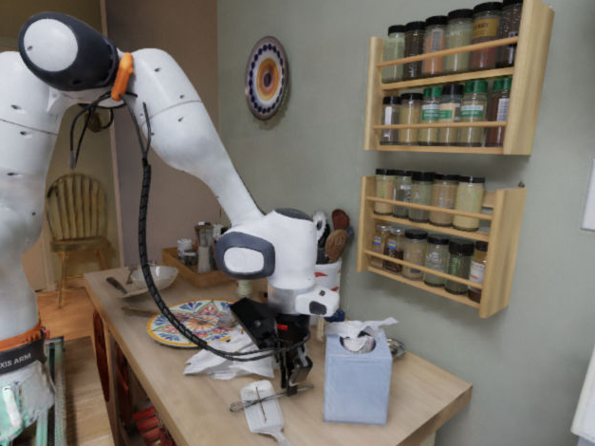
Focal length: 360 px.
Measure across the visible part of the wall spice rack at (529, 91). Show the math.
Physical size ≈ 33.3 cm
Edge pixels: (368, 70), (544, 75)
Size in the image = √((544 - 368)² + (75 - 70)²) = 176 px
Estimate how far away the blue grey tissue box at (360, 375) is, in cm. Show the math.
Physical size ≈ 11.5 cm
Edge pixels: (324, 373), (390, 377)
Size in the image = √((390 - 324)² + (377 - 373)²) = 66 px
Distance = focal length × physical size / size in the image = 360 × 11.5 / 66 = 62.7 cm
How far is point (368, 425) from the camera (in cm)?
65.0
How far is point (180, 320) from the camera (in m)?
0.988
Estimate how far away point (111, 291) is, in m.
1.167
